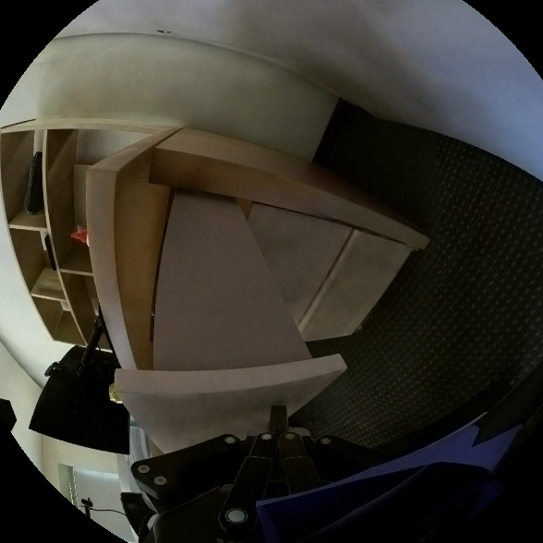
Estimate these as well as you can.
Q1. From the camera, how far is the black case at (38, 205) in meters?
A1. Approximately 0.455 meters.

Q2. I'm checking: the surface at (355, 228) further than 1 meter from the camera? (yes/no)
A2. No.

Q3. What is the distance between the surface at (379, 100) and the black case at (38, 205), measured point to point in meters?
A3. Approximately 1.270 meters.

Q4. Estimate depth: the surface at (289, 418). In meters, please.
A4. Approximately 1.180 meters.

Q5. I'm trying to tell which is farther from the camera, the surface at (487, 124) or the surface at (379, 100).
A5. The surface at (379, 100).

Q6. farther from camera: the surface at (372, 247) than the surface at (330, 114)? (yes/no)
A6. No.

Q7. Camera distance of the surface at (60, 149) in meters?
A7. Approximately 0.455 meters.

